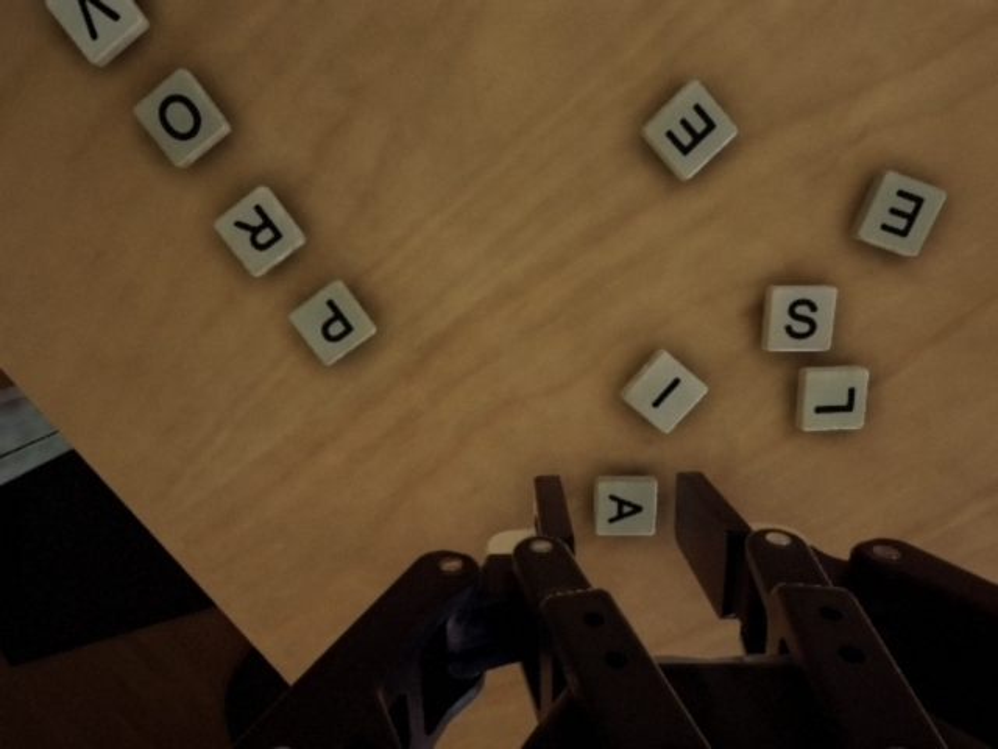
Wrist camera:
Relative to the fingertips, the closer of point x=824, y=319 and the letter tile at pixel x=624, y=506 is the letter tile at pixel x=624, y=506.
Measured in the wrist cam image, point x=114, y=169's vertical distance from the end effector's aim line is 0.092 m up.
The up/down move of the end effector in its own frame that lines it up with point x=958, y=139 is 0.099 m up.
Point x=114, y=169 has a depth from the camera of 0.167 m.
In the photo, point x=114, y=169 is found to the left of the gripper.
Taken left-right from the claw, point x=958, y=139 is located 0.092 m right.
